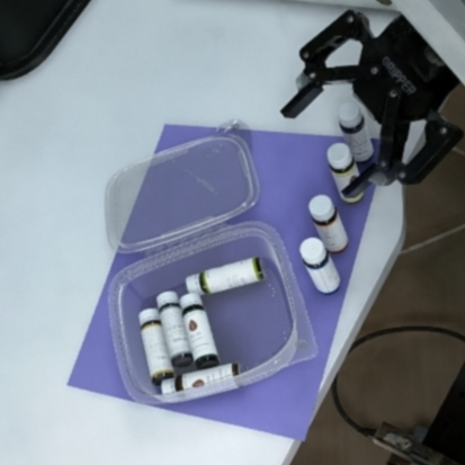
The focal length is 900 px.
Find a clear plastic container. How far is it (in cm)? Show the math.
Position in the image: (176, 202)
Edge pixels: (108, 294), (281, 238)
Apparent span = sqrt((281 - 108)^2 + (294 - 238)^2) = 182 px
Actual span ≈ 17.8 cm
Depth = focal length * actual span / apparent span = 900 * 17.8 / 182 = 88.0 cm
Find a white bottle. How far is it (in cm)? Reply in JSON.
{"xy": [151, 334], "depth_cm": 89.1}
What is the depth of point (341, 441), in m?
1.544
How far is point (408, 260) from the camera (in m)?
1.645
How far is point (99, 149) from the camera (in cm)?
106.5
